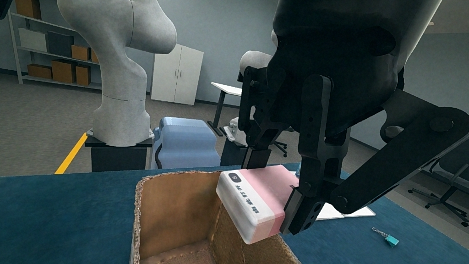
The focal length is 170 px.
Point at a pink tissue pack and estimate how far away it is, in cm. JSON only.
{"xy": [250, 215], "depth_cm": 10.3}
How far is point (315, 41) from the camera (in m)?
0.094
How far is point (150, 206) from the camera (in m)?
0.227
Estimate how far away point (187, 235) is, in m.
0.284
